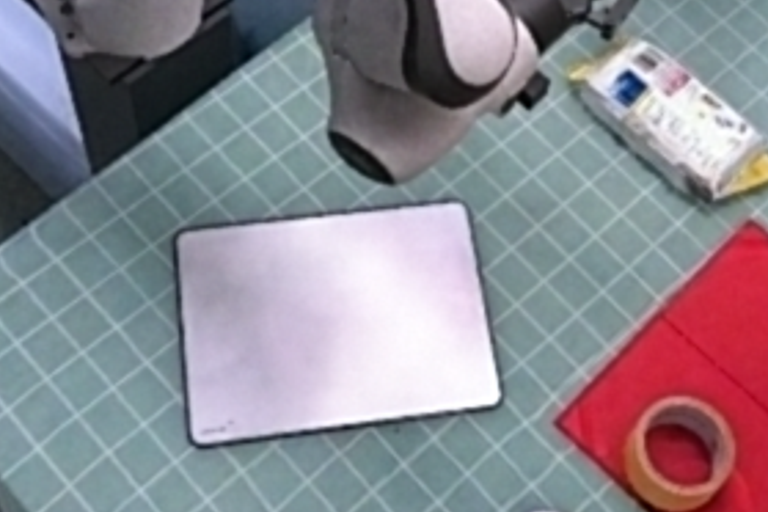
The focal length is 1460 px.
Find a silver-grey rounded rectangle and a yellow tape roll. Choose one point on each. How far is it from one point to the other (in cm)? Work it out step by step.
Silver-grey rounded rectangle: at (425, 339), depth ≈ 142.9 cm
Yellow tape roll: at (717, 430), depth ≈ 136.9 cm
Offset in the image plane ≈ 28.8 cm
Depth offset = 142.9 - 136.9 = 6.0 cm
Total distance = √(offset in the image plane² + depth offset²) = √(28.8² + 6.0²) = 29.4 cm
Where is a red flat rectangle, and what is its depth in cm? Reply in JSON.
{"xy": [766, 342], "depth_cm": 146.9}
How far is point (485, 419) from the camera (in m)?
1.399
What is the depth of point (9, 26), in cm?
207.6
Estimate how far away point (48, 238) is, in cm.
144.4
